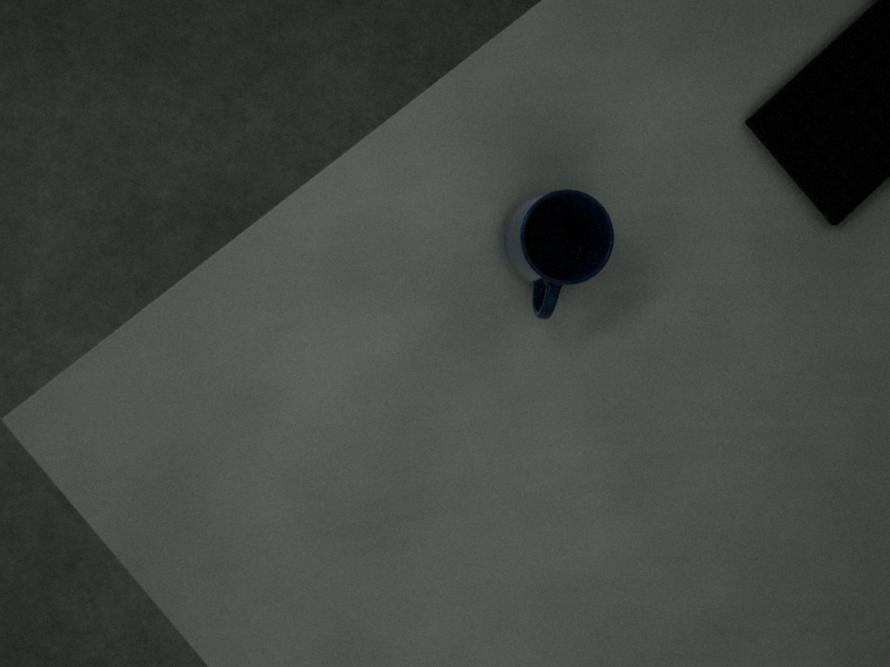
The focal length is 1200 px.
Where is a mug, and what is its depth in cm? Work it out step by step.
Position in the image: (567, 234)
Edges: (538, 197), (580, 282)
Span in pixels = sqrt((580 - 538)^2 + (282 - 197)^2) = 95 px
Physical span ≈ 7.9 cm
Distance = focal length * physical span / span in pixels = 1200 * 7.9 / 95 = 99.8 cm
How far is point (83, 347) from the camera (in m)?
1.755
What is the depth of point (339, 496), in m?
1.085
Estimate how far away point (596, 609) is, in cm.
111.7
